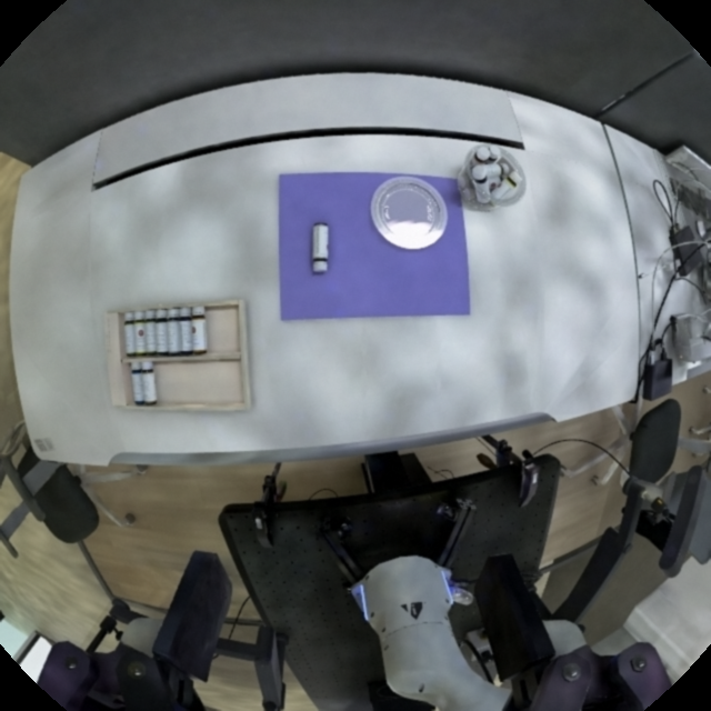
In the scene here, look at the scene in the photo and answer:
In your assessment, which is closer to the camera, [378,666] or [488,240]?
[488,240]

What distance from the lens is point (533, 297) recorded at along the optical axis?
0.540 metres

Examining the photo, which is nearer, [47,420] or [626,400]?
[47,420]

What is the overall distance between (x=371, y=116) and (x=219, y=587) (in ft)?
2.174

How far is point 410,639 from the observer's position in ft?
0.982

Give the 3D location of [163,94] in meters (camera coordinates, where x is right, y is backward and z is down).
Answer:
(-0.415, -0.426, -0.565)

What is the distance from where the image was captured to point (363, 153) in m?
0.485

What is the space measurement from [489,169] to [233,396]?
0.591 meters

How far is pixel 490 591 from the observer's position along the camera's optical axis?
67mm

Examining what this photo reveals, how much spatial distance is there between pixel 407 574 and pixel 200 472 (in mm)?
1159

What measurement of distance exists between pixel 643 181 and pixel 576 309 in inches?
21.47

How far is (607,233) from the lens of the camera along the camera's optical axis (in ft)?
1.773

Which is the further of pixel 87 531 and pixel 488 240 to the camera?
pixel 87 531

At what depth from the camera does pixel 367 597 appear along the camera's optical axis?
1.379 feet

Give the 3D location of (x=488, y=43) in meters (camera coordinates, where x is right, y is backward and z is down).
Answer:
(0.263, -0.365, -0.618)

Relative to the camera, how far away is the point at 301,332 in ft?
1.680

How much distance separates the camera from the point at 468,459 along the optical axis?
1.347 m

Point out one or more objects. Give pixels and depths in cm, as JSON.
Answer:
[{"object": "wooden tray", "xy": [222, 380], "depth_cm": 50.8}, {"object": "white bottle", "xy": [318, 247], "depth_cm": 47.4}, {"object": "clear round lid", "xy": [421, 218], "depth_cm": 50.3}, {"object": "purple mat", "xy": [366, 271], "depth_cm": 50.8}, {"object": "clear container", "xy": [517, 194], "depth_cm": 44.2}]
